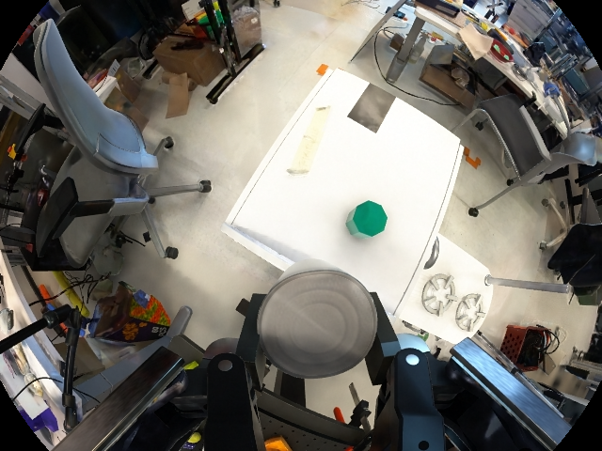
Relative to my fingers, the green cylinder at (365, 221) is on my right.
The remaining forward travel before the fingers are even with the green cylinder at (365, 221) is 14.7 centimeters.
